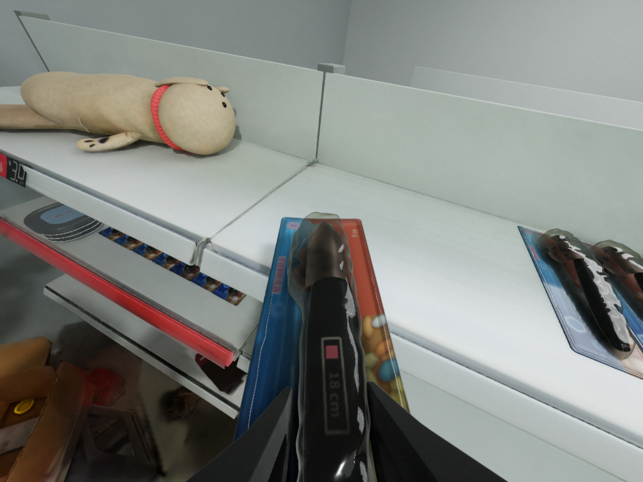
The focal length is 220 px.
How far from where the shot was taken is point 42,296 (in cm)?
99.3

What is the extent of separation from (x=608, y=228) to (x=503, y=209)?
133mm

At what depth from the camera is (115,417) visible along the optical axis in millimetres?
1117

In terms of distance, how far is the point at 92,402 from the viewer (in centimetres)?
113.8

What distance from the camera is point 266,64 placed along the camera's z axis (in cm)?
39.2

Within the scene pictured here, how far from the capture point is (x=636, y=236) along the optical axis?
1.039 ft

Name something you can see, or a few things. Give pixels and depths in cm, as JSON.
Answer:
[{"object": "stool", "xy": [95, 465], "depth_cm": 72.9}, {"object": "dark oval container", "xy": [57, 236], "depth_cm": 57.9}, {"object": "cream plush toy", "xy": [104, 110], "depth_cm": 35.7}]

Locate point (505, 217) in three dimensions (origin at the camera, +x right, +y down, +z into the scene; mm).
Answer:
(315, -40, 373)

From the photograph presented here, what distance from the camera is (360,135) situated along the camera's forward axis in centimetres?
39.5

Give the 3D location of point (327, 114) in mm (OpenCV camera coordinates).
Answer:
(11, -231, 397)

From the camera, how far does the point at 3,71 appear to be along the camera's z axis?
0.708 meters

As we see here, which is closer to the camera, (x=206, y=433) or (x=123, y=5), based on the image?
(x=123, y=5)

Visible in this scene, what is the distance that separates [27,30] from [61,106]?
0.566 m

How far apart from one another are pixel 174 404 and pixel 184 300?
1.052 meters

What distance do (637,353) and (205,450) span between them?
1.531 metres

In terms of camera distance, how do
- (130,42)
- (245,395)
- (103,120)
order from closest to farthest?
(245,395)
(103,120)
(130,42)

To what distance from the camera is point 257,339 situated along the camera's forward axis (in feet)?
0.384

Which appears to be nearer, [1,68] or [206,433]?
[1,68]
